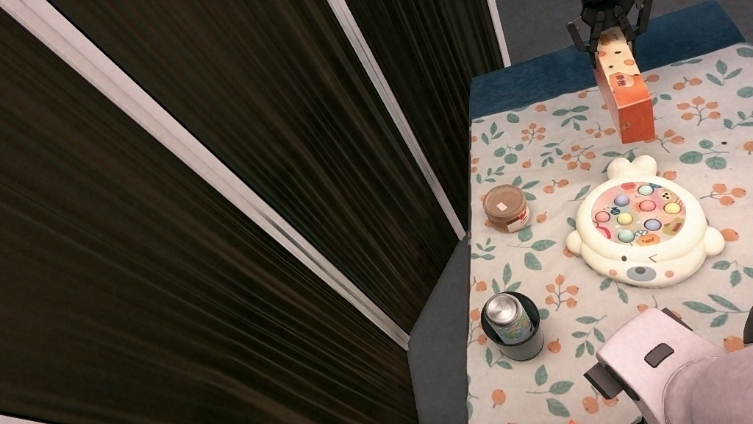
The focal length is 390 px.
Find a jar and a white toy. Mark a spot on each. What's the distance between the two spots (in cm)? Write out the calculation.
Jar: at (523, 220), depth: about 79.7 cm
White toy: at (630, 233), depth: about 65.1 cm
Offset in the image plane: about 12.7 cm
Depth offset = 79.7 - 65.1 = 14.6 cm
Straight-line distance = sqrt(offset in the image plane^2 + depth offset^2) = sqrt(12.7^2 + 14.6^2) = 19.4 cm
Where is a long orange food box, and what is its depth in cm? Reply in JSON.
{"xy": [615, 77], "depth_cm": 67.7}
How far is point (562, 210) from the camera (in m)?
0.796
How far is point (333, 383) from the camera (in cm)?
95.5
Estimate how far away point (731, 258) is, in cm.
61.5
